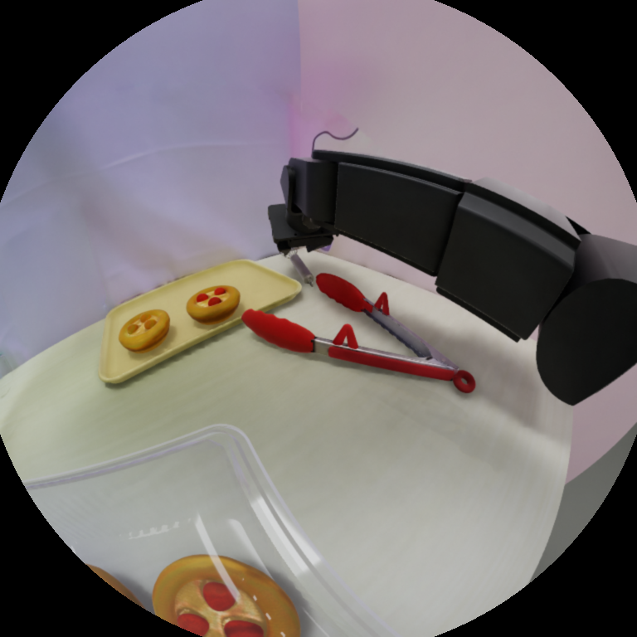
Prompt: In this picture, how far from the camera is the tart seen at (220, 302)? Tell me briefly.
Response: Around 26.4 cm.

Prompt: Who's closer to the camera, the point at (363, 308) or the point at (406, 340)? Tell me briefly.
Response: Looks like the point at (406, 340).

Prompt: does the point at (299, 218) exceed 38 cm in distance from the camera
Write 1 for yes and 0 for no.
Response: 0

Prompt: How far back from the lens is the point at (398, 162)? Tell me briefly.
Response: Estimated at 13.3 cm.

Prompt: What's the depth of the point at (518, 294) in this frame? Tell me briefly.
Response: About 10.0 cm.

